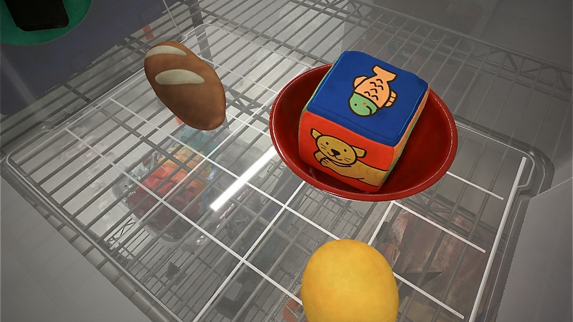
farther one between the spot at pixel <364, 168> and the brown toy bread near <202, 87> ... brown toy bread near <202, 87>
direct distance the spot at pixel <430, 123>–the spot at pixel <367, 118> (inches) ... 4
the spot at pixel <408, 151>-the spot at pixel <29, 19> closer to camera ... spot at pixel <29, 19>
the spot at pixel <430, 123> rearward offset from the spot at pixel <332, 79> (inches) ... 2
